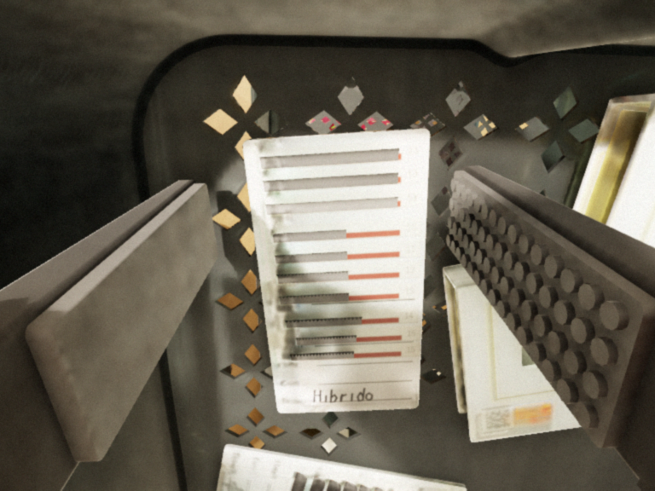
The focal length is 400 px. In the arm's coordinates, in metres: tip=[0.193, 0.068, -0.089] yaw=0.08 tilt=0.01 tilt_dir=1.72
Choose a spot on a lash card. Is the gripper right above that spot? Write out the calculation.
Lash card: pixel (355, 335)
Spot straight below the gripper: (328, 201)
Gap right in the image ≈ 0.007 m
Gap up in the image ≈ -0.046 m
Image right, in the arm's axes = (cos(yaw), sin(yaw)) = (cos(0.08), sin(0.08)) = (0.997, 0.080)
Image up, in the arm's axes = (-sin(yaw), cos(yaw)) = (-0.080, 0.997)
Move = gap right · image right + gap up · image up = 0.007 · (0.997, 0.080) + (-0.046) · (-0.080, 0.997) = (0.011, -0.045) m
New position = tip + move = (0.193, 0.068) + (0.011, -0.045) = (0.204, 0.023) m
Length of the move = √(0.011² + (-0.045)²) = 0.046 m
Lined up (within 0.02 m)? 0.046 ≥ 0.02, so no
